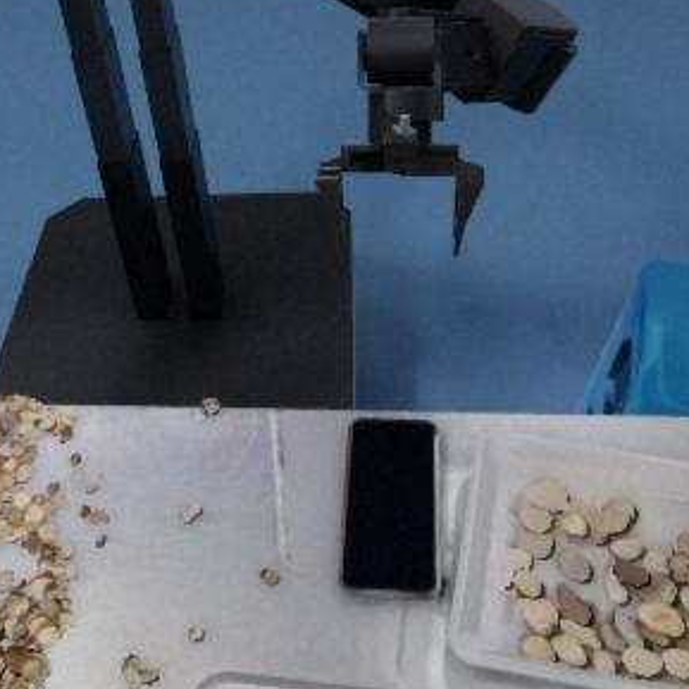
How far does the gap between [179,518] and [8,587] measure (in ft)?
0.47

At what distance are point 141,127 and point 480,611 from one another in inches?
77.81

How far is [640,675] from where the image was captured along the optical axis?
0.70 metres

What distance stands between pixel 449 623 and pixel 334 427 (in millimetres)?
201

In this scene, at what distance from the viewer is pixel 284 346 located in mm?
1582

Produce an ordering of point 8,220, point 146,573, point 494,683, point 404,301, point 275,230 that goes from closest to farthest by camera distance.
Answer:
point 494,683 < point 146,573 < point 275,230 < point 404,301 < point 8,220

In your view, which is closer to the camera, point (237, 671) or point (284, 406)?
point (237, 671)

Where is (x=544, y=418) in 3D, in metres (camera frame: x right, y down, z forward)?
(0.179, 0.064, 0.857)

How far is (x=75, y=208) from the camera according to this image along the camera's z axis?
6.018 feet

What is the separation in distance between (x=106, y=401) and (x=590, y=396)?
2.677 ft

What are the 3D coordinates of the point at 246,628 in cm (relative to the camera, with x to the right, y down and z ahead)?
(-7.5, 21.3, 73.8)

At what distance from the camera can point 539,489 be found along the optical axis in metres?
0.80

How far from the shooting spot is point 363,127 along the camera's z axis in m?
2.40

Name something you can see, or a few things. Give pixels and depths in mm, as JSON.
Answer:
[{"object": "black phone", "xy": [392, 480], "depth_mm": 806}]

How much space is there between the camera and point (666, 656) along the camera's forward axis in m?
0.71

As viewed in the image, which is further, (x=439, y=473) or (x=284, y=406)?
(x=284, y=406)

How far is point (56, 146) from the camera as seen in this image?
7.842 ft

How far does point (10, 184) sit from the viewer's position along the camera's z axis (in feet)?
7.52
